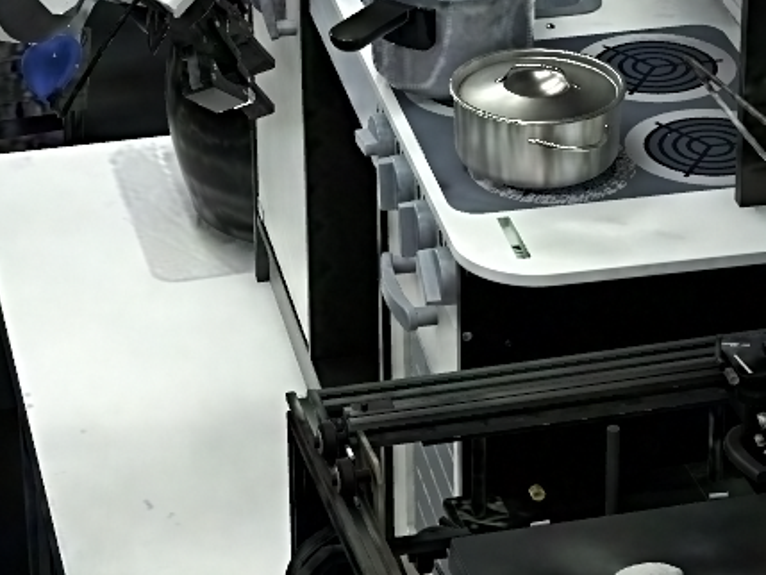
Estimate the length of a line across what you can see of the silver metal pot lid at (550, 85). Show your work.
True span ≈ 12.0 cm
Edges: (450, 85), (626, 85)
Span in pixels = 626 − 450 = 176 px
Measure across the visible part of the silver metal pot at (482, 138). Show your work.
True span ≈ 11.1 cm
Edges: (455, 139), (619, 142)
Span in pixels = √((619 − 455)² + (142 − 139)²) = 164 px
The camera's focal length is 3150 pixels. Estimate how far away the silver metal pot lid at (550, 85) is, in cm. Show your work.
Depth = focal length × true span ÷ span in pixels = 3150 × 12.0 ÷ 176 = 214.8 cm
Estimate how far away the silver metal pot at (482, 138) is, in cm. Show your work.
Depth = focal length × true span ÷ span in pixels = 3150 × 11.1 ÷ 164 = 213.2 cm
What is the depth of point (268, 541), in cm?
270.6
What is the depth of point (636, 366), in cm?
201.2
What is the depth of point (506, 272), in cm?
204.5
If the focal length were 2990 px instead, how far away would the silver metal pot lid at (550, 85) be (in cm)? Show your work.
Depth = focal length × true span ÷ span in pixels = 2990 × 12.0 ÷ 176 = 203.9 cm
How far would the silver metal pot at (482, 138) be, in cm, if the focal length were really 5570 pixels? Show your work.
Depth = focal length × true span ÷ span in pixels = 5570 × 11.1 ÷ 164 = 377.0 cm
